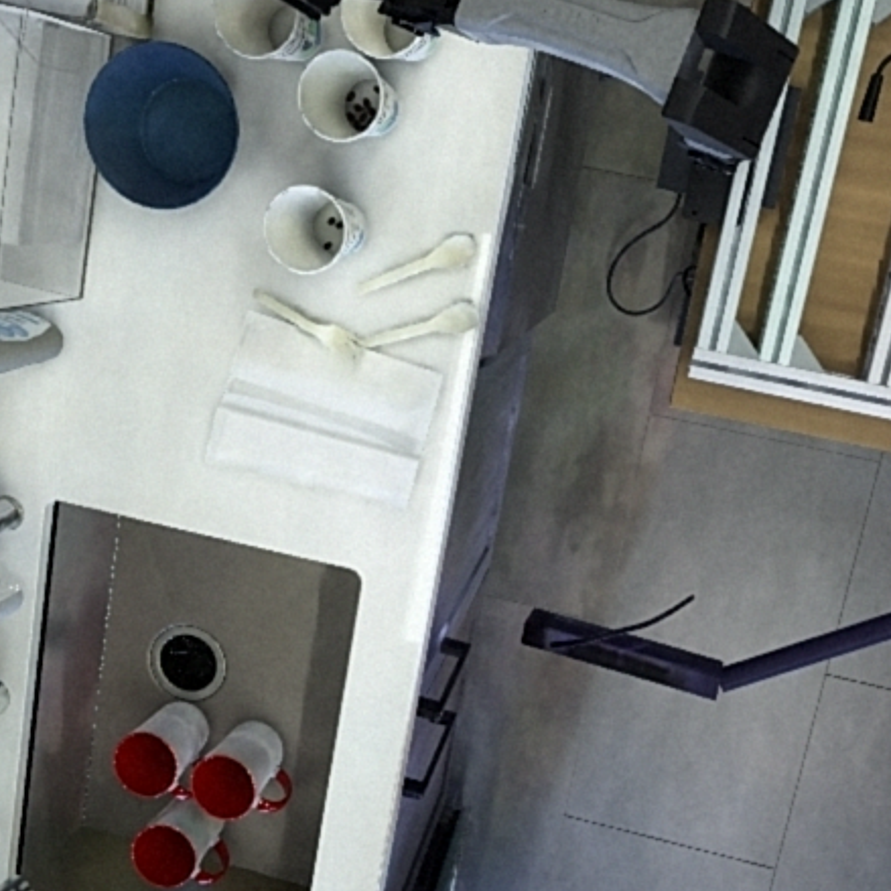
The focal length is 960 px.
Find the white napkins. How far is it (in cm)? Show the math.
Pixel: (295, 417)
Opposite edges: (225, 386), (426, 441)
Size in the image = √((426 - 225)² + (441 - 386)²) = 208 px
Actual size ≈ 24.8 cm
Depth = focal length · actual size / size in the image = 960 · 24.8 / 208 = 114.5 cm
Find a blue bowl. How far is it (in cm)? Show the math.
Pixel: (171, 108)
Opposite edges: (161, 40), (161, 209)
Size in the image = 209 - 40 = 169 px
Actual size ≈ 17.7 cm
Depth = focal length · actual size / size in the image = 960 · 17.7 / 169 = 100.5 cm
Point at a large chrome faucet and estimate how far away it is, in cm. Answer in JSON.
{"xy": [15, 889], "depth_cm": 99.5}
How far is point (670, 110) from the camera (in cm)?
68.1
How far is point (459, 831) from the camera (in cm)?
194.3
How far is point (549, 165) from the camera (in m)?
1.357
